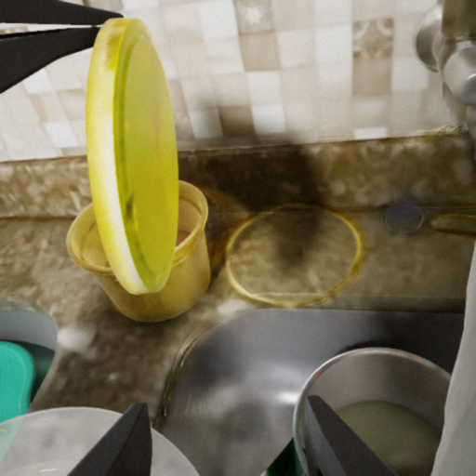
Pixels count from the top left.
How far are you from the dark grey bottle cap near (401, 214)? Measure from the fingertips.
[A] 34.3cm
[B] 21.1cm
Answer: [A]
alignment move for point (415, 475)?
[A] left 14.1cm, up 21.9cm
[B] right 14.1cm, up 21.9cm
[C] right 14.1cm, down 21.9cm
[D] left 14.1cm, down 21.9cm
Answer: [C]
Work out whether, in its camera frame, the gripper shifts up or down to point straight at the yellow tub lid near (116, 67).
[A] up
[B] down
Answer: [A]
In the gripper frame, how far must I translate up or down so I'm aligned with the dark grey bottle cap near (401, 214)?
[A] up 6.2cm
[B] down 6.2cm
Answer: [B]
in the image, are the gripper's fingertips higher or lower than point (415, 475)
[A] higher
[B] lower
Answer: [A]
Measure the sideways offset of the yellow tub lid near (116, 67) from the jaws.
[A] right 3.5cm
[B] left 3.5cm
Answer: [B]
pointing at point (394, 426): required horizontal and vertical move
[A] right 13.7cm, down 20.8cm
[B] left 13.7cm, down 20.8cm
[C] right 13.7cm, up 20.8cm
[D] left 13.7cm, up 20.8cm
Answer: [A]
